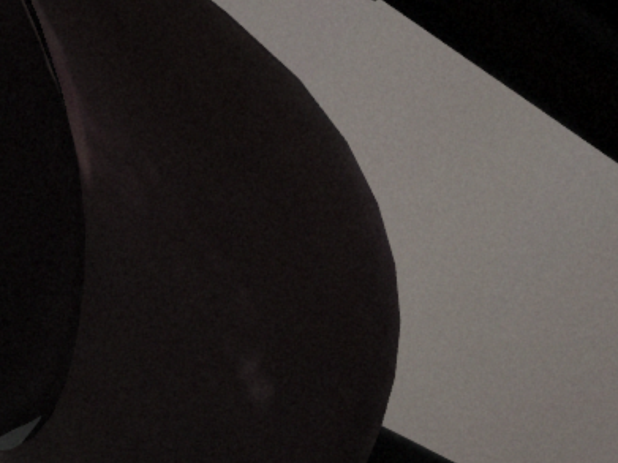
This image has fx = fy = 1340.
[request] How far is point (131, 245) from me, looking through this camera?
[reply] I'd estimate 28.6cm.
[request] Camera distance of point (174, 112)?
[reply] It's roughly 28.3cm from the lens.
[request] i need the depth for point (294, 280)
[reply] That's 29.7cm.
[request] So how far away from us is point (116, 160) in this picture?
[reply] 28.4cm from the camera.
